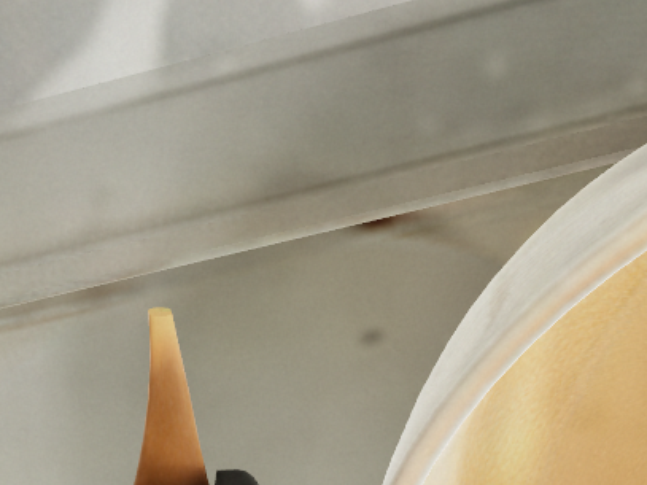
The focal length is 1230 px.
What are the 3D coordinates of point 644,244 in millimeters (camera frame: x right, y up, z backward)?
(34, 0, -138)

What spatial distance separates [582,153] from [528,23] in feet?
0.08

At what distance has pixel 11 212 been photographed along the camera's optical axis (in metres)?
0.21

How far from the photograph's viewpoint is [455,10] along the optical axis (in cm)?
20.7

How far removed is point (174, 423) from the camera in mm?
103

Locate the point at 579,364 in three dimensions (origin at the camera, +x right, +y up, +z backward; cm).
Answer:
(4.6, -2.2, -22.8)

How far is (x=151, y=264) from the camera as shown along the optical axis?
0.698 feet

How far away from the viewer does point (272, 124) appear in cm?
20.9

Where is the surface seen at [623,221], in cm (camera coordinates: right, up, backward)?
(3.3, 0.2, -14.1)

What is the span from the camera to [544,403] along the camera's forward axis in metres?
0.23

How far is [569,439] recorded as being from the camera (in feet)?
0.77

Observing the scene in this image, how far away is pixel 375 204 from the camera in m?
0.21

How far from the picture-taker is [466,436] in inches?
8.14
